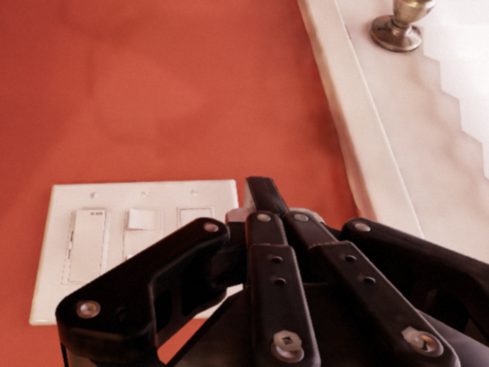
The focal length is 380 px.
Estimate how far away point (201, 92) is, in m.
0.419
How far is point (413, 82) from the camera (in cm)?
43.6
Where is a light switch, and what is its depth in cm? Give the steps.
Position in the image: (88, 247)
Edge pixels: (83, 281), (90, 209)
Size in pixels = sqrt((90 - 83)^2 + (281 - 209)^2) = 72 px
Physical size: about 6.1 cm
Depth = focal length * physical size / size in pixels = 380 * 6.1 / 72 = 32.2 cm
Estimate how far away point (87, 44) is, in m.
0.454
